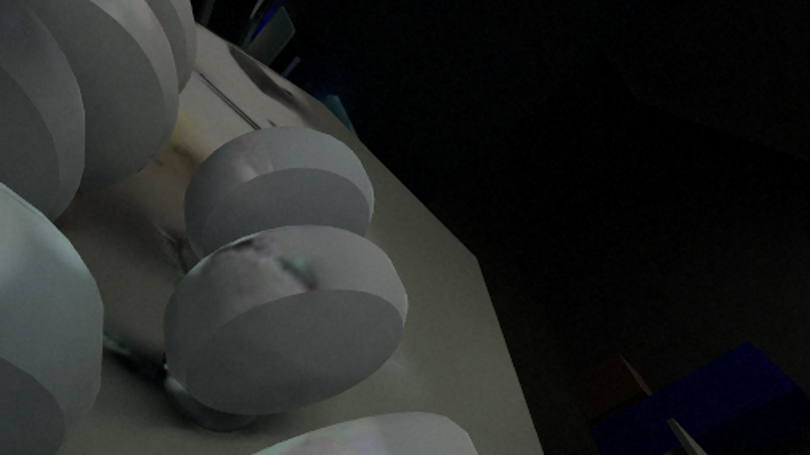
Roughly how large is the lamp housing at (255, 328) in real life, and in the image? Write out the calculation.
Real span ≈ 12.3 cm
Endpoints: (162, 361), (399, 279)
Span in the image = √((399 - 162)² + (361 - 279)²) = 251 px
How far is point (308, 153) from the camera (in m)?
0.296
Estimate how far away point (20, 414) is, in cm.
11.0
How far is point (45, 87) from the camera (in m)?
0.162
